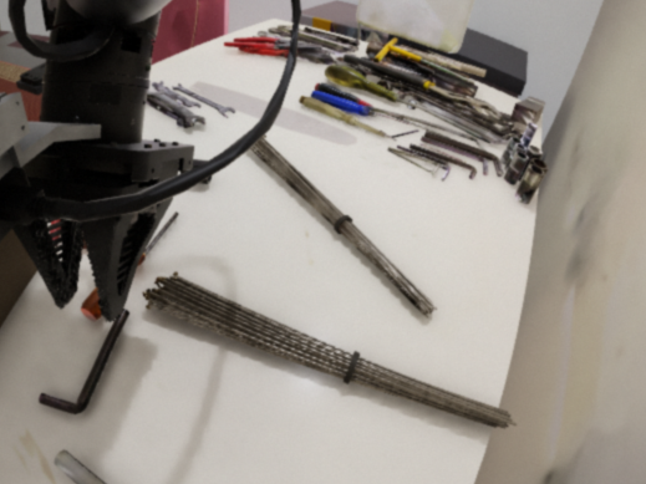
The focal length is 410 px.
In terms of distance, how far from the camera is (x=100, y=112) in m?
0.160

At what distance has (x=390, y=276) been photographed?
12.38 inches

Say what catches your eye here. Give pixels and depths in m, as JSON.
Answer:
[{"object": "hex key", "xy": [95, 378], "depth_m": 0.221}]

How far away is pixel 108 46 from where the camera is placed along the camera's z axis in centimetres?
15.1

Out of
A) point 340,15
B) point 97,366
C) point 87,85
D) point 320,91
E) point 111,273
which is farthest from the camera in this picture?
point 340,15

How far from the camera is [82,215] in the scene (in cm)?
11.5

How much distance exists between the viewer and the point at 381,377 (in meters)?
0.244

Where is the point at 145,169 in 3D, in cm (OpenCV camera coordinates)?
(-7.5, -3.1, 15.8)

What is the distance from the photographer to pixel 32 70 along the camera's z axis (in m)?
0.518

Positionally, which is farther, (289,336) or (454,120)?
(454,120)

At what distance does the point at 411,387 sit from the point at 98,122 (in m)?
0.231

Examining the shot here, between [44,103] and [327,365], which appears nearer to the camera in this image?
[44,103]

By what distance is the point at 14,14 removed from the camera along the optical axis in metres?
0.089

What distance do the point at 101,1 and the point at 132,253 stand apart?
0.141m

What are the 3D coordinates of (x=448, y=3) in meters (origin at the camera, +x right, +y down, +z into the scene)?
(0.227, -0.424, 0.612)

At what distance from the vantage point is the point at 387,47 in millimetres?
641

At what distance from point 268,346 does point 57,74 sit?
0.665 feet

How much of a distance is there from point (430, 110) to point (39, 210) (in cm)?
51.2
